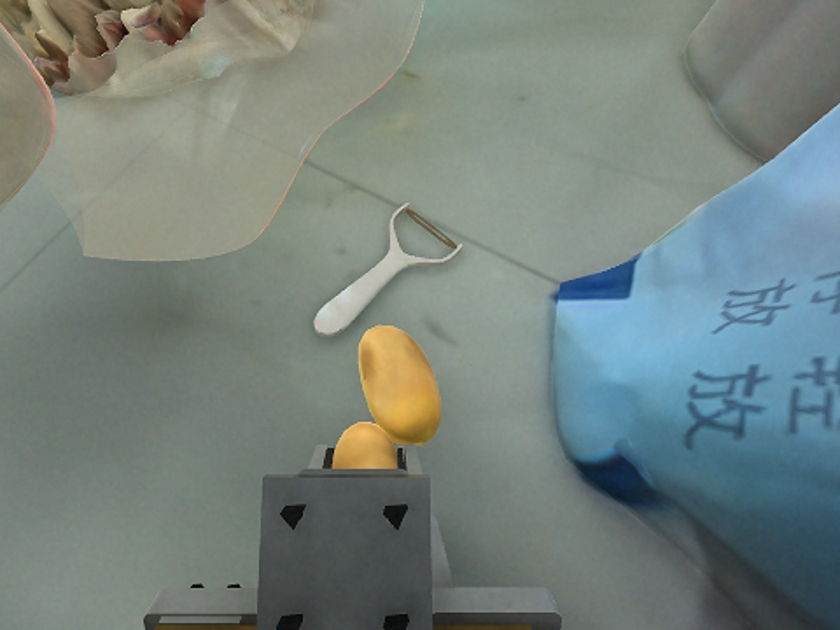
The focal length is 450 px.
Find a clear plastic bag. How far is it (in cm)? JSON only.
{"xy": [128, 184], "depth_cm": 33.8}
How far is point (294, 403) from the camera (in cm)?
28.3
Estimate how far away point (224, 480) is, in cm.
26.5
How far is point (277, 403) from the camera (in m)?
0.28
